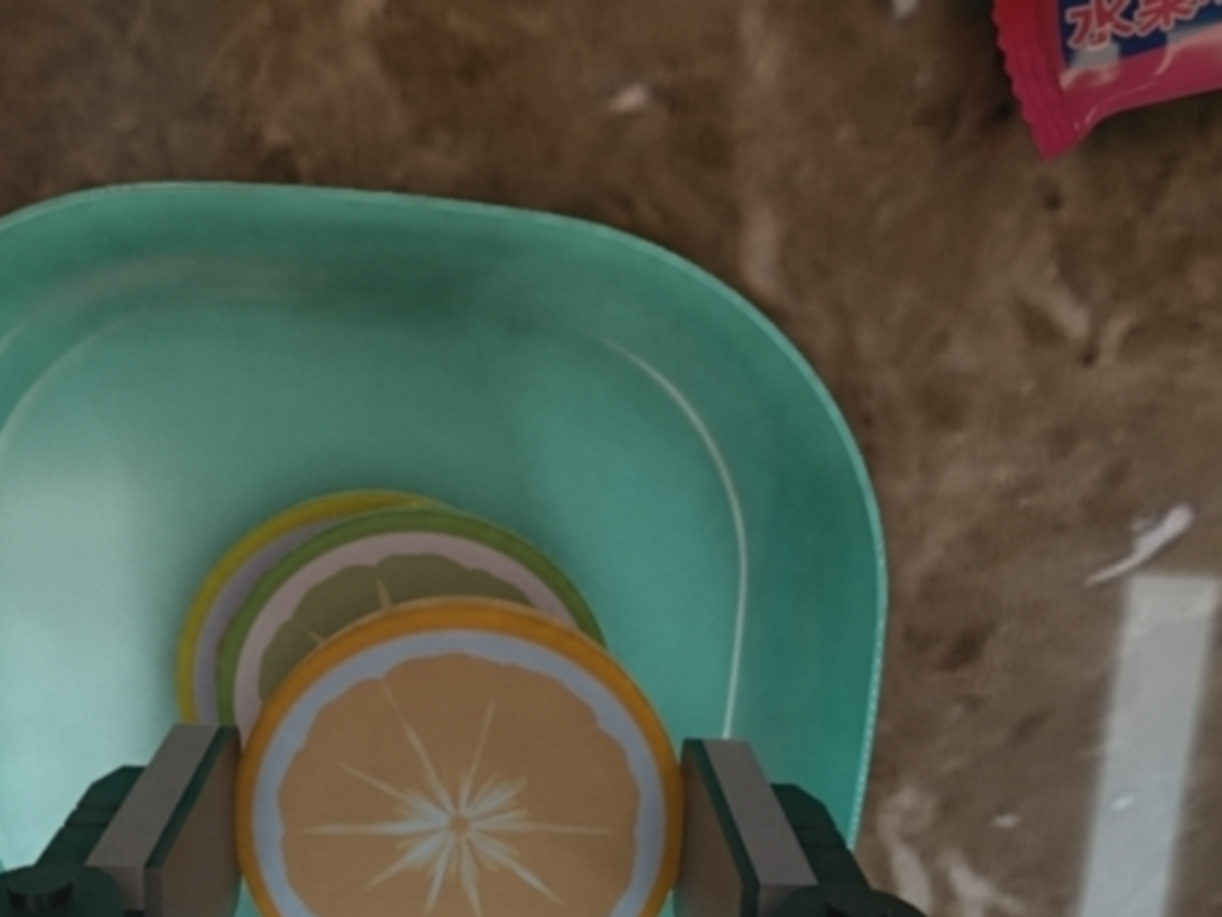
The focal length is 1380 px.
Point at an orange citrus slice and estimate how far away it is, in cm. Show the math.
Pixel: (548, 775)
Opposite edges: (235, 810), (683, 810)
Apparent span = 683 - 235 = 448 px
Physical span: about 4.9 cm
Distance from the camera = focal length * physical span / apparent span = 1380 * 4.9 / 448 = 15.1 cm
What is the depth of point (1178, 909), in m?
0.203
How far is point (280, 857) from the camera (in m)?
0.153
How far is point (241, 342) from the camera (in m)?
0.178
